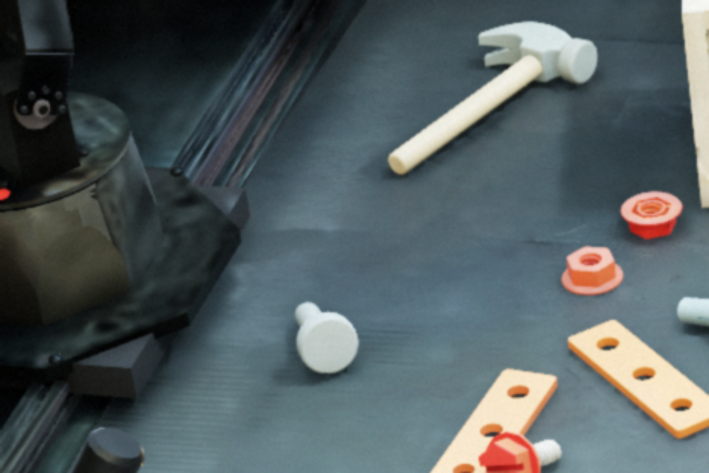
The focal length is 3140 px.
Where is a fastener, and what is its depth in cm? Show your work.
Location: (323, 344)
Edges: (326, 312), (329, 374)
Apparent size = √((329 − 326)² + (374 − 312)²) = 62 px
True size ≈ 3.4 cm
Distance from the camera = focal length × true size ÷ apparent size = 3140 × 3.4 ÷ 62 = 172.2 cm
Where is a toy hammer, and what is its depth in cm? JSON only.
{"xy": [555, 52], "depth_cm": 192.5}
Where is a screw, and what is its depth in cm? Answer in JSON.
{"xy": [520, 467], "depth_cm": 156.9}
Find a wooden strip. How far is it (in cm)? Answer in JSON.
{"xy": [468, 441], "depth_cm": 161.8}
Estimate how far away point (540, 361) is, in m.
1.684
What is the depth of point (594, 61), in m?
1.932
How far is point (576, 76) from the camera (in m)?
1.921
